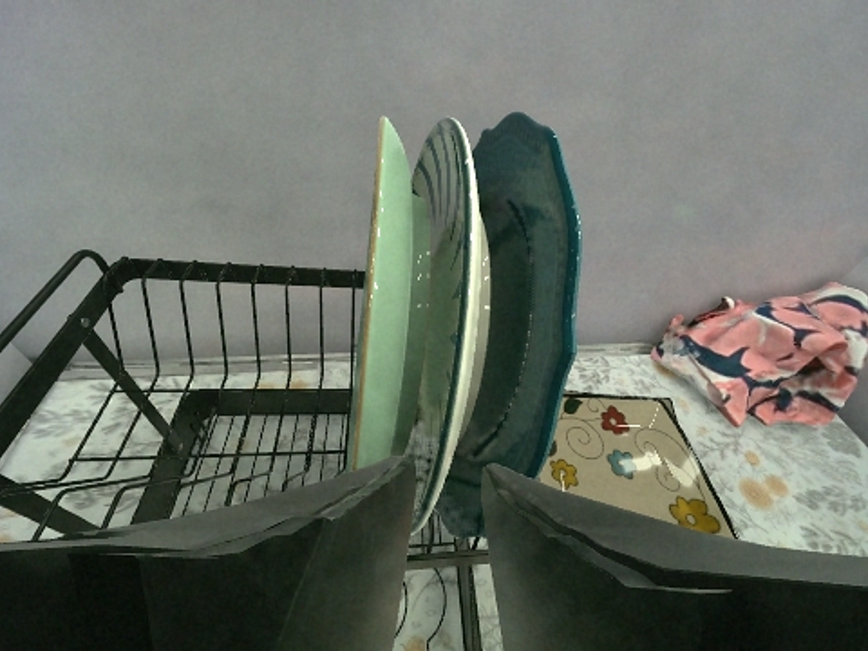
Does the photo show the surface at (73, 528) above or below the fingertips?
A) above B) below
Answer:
B
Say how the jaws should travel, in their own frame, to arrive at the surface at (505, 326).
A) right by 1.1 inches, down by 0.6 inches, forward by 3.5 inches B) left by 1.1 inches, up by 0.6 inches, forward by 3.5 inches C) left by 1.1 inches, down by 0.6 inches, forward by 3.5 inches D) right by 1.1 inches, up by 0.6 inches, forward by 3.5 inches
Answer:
A
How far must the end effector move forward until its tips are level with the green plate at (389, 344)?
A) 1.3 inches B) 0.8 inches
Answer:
A
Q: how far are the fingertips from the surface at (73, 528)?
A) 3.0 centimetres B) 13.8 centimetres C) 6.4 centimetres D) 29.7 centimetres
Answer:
D
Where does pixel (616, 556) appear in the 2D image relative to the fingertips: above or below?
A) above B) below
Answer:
B
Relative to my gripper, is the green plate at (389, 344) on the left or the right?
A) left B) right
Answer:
A
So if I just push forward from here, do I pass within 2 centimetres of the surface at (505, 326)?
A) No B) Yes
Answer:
A
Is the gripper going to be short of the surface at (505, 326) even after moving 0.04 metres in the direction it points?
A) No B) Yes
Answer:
B
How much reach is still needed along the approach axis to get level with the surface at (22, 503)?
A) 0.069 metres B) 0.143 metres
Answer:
A
